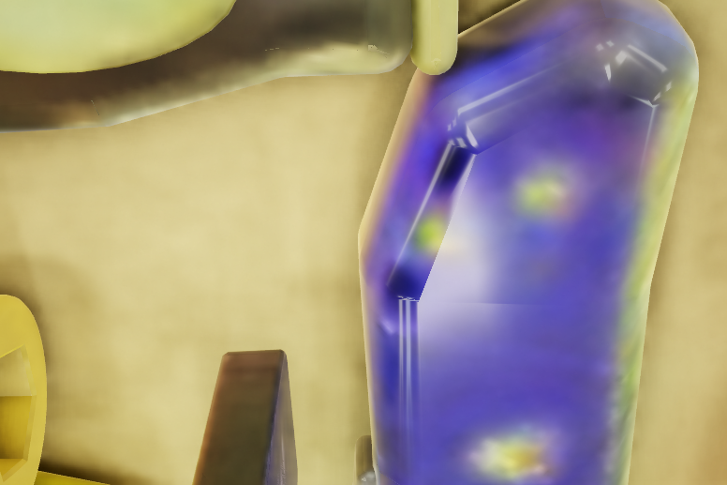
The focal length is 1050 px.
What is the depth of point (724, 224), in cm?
13.8
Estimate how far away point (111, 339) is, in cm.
14.1
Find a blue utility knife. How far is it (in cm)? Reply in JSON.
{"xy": [535, 298], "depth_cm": 11.8}
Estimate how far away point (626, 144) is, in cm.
10.8
